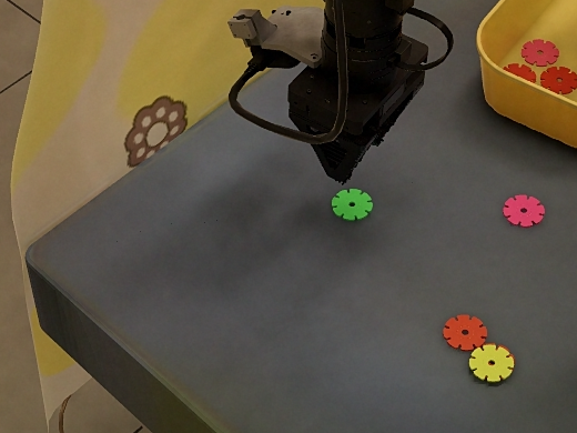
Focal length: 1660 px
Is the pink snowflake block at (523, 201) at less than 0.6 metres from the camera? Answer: No
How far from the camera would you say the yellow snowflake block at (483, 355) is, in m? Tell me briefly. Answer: Depth: 1.25 metres.
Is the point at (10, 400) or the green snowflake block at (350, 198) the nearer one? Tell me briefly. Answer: Going with the green snowflake block at (350, 198).
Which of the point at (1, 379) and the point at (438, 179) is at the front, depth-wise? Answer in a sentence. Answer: It looks like the point at (438, 179) is nearer.
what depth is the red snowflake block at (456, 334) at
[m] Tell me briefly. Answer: Roughly 1.27 metres.
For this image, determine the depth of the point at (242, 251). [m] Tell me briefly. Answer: 1.33 metres or so.
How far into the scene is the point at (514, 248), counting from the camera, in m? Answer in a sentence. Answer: It's roughly 1.33 metres from the lens.
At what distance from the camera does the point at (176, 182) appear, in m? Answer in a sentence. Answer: I'd estimate 1.38 metres.
